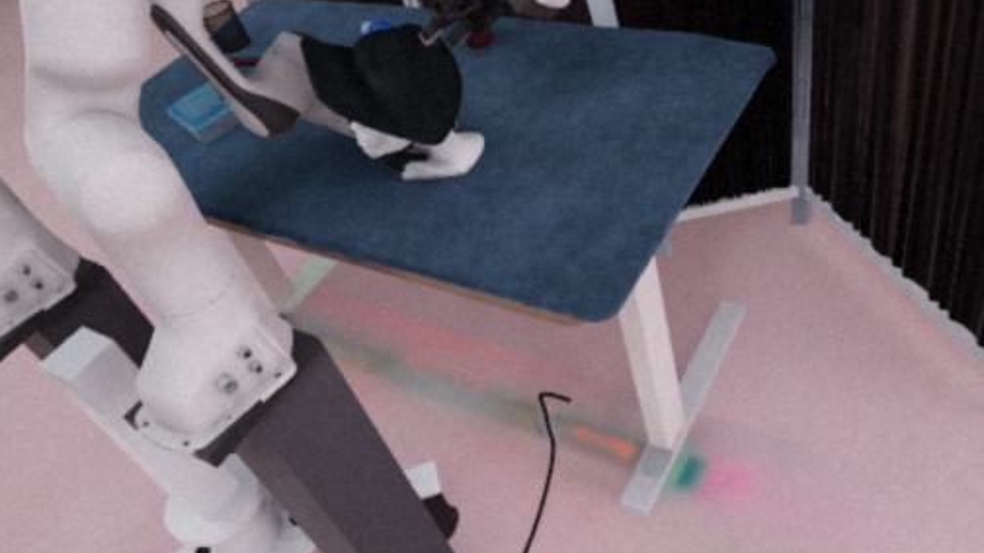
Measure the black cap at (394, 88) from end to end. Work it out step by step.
Physical size ≈ 21.2 cm
Edge pixels: (318, 99), (462, 79)
Size in pixels = √((462 - 318)² + (99 - 79)²) = 145 px
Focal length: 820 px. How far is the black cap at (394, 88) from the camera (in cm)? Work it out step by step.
Depth = focal length × physical size / size in pixels = 820 × 21.2 / 145 = 119.9 cm
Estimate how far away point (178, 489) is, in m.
1.32
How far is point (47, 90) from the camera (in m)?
0.84
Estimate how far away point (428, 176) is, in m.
1.35
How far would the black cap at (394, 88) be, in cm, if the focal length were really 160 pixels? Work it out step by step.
Depth = focal length × physical size / size in pixels = 160 × 21.2 / 145 = 23.4 cm
